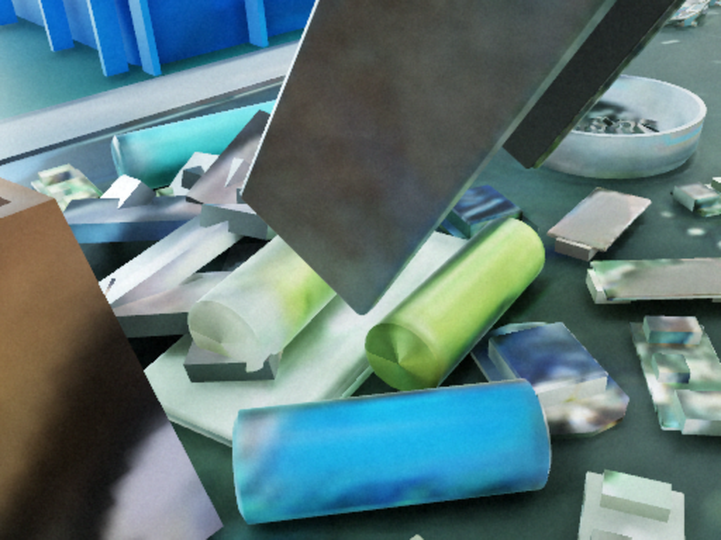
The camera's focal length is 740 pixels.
Between the blue battery at (364, 439) and the pinkish-grey circuit board at (586, 234), what's the distance? Reply in plain English.
Somewhere around 0.097 m.
Can you tell how far the green battery at (486, 280) is from the camera? Reply in plain English.
0.151 m from the camera.
Figure out the depth difference between the green circuit board at (685, 348) and the closer blue battery at (364, 439)
Reply in plain English.
by 0.038 m
From the camera's point of view, is pixel (656, 10) or the pinkish-grey circuit board at (586, 234) farther away? Reply in plain English.
The pinkish-grey circuit board at (586, 234), I'd say.
closer to camera: pixel (272, 265) or pixel (117, 348)? Reply in plain English.
pixel (117, 348)
